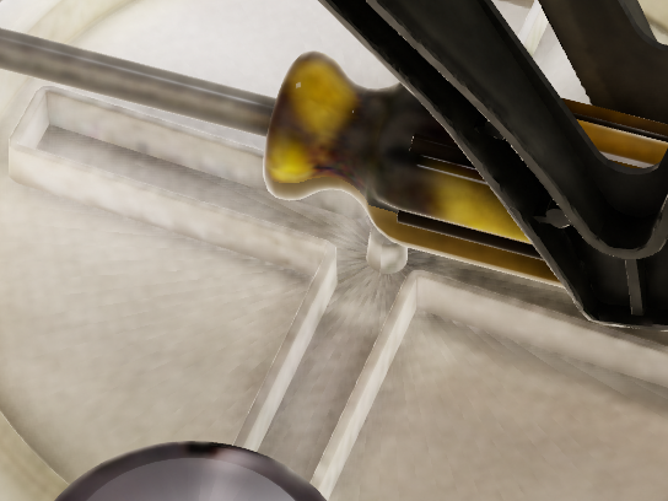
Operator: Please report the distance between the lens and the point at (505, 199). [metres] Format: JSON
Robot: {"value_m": 0.414}
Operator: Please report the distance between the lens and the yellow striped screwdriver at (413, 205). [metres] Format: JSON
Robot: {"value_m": 0.429}
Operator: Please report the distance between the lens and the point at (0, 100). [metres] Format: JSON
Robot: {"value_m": 0.467}
